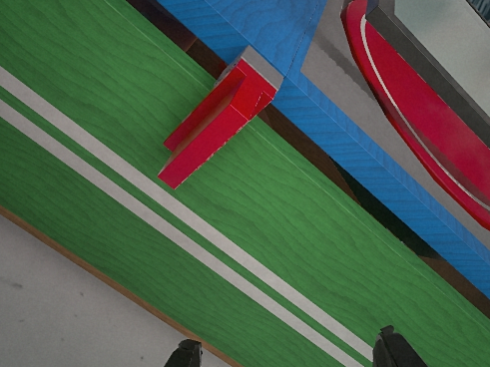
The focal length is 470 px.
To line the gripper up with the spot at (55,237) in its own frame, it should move 0.102 meters to the left and 0.054 meters down.
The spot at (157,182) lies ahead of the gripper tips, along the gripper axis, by 0.093 meters.
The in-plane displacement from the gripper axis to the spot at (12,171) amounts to 0.109 meters to the left and 0.016 meters down.
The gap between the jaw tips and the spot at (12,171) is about 0.155 meters.
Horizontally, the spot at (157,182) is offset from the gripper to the left.
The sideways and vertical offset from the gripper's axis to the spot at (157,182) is 0.046 meters to the left and 0.013 meters down.
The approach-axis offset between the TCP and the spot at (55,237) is 0.112 meters.
